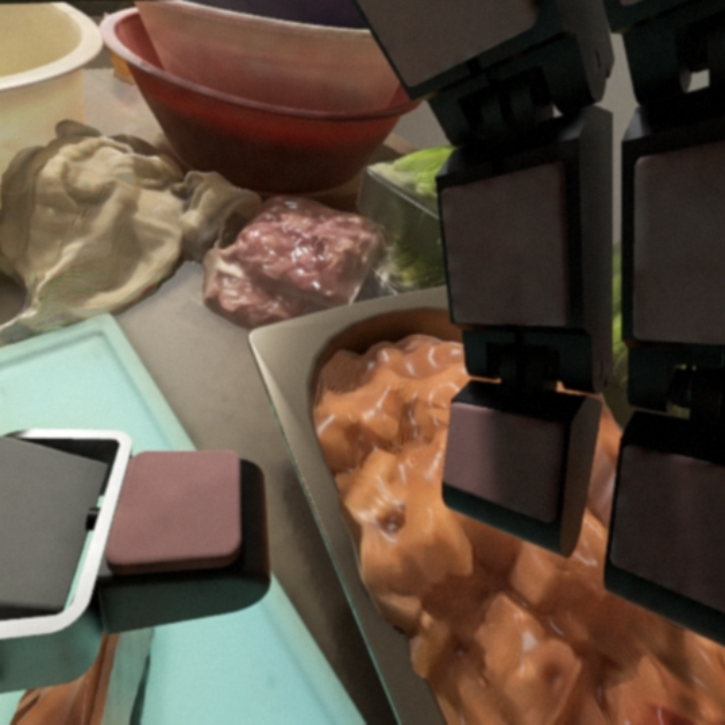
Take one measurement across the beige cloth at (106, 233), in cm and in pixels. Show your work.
Actual span ≈ 12.7 cm
Edges: (50, 140), (146, 298)
Apparent span = √((146 - 50)² + (298 - 140)²) = 185 px
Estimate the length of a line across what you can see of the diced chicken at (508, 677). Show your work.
Actual span ≈ 3.2 cm
Edges: (482, 702), (552, 638)
Apparent span = √((552 - 482)² + (702 - 638)²) = 95 px
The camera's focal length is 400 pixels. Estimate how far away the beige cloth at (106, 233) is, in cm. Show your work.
Depth = focal length · actual span / apparent span = 400 · 12.7 / 185 = 27.5 cm
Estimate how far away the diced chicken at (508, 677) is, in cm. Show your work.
Depth = focal length · actual span / apparent span = 400 · 3.2 / 95 = 13.5 cm
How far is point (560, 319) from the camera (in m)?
0.074
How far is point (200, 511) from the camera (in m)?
0.069
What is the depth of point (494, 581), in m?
0.143
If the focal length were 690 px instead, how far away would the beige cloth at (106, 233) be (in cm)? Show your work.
Depth = focal length · actual span / apparent span = 690 · 12.7 / 185 = 47.4 cm
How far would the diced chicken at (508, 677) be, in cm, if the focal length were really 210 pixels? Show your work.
Depth = focal length · actual span / apparent span = 210 · 3.2 / 95 = 7.1 cm
